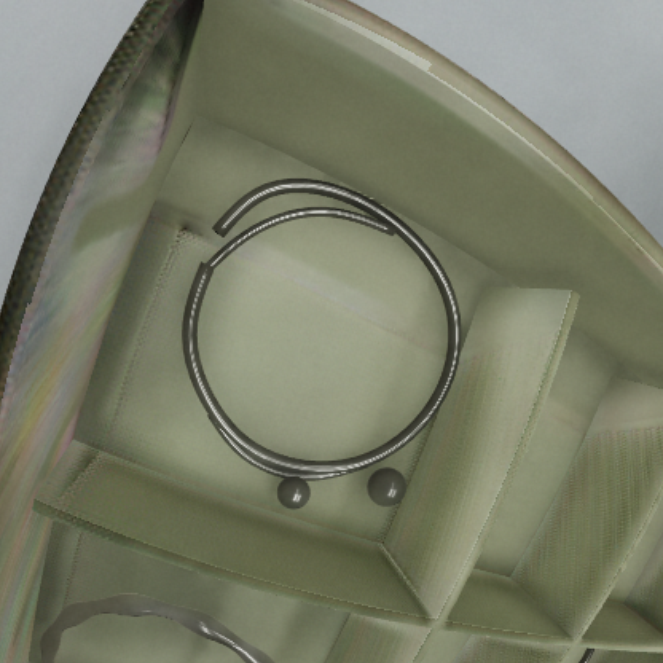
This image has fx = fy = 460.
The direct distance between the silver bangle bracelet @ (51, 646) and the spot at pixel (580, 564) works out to 0.142 m.
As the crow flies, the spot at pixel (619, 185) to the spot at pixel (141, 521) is 0.173 m.
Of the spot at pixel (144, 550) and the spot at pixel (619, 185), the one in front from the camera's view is the spot at pixel (144, 550).
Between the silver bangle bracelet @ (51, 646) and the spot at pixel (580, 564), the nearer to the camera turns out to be the silver bangle bracelet @ (51, 646).
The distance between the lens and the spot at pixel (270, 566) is 0.083 m.
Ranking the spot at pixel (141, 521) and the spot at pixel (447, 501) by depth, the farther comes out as the spot at pixel (447, 501).
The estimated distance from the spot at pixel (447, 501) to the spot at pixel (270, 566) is 0.044 m.
